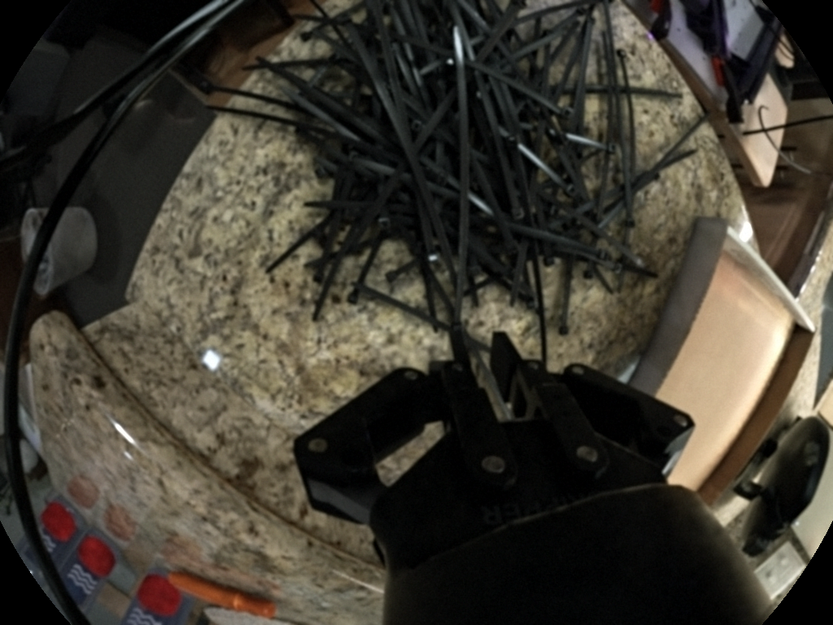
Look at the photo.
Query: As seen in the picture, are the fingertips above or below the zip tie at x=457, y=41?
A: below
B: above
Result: A: below
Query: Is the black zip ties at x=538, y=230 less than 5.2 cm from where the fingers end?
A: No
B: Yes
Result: A: No
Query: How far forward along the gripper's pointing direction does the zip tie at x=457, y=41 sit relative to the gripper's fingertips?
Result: 1.6 cm
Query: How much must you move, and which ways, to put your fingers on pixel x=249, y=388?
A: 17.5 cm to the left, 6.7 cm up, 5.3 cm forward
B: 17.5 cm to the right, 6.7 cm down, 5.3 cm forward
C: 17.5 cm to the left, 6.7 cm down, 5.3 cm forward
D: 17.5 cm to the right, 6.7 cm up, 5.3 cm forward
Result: C: 17.5 cm to the left, 6.7 cm down, 5.3 cm forward
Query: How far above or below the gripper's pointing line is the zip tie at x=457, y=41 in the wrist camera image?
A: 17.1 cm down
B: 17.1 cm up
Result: B: 17.1 cm up
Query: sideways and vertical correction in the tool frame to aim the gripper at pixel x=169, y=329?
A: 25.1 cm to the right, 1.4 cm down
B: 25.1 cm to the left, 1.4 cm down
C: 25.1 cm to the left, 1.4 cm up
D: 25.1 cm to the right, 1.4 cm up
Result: B: 25.1 cm to the left, 1.4 cm down
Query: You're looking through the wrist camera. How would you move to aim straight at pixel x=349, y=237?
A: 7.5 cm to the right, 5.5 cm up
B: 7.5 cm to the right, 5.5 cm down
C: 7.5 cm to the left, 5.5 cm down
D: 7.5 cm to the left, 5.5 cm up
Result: D: 7.5 cm to the left, 5.5 cm up
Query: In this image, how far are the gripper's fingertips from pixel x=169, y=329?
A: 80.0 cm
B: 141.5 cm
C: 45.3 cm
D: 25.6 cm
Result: D: 25.6 cm
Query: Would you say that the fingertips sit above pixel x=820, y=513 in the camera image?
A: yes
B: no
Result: A: yes
